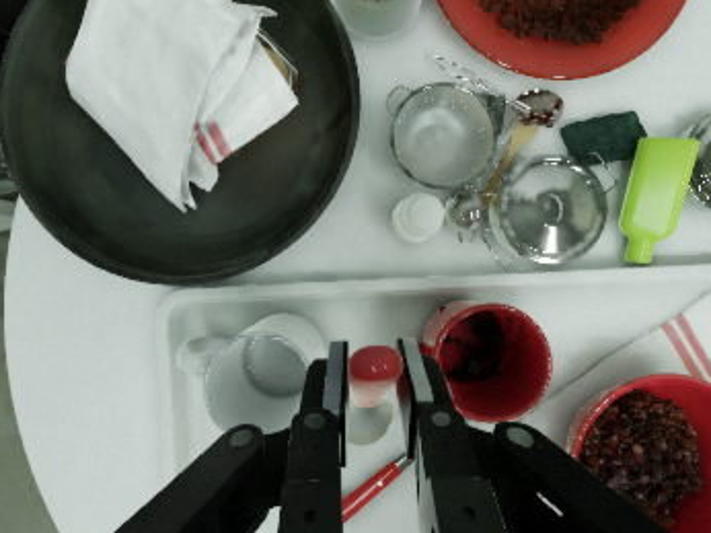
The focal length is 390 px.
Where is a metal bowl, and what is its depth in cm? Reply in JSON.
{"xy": [453, 134], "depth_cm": 38.1}
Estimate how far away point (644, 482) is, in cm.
35.3
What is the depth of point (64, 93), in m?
0.378
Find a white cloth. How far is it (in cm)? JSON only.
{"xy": [198, 75], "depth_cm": 28.7}
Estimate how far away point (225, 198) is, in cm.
38.4
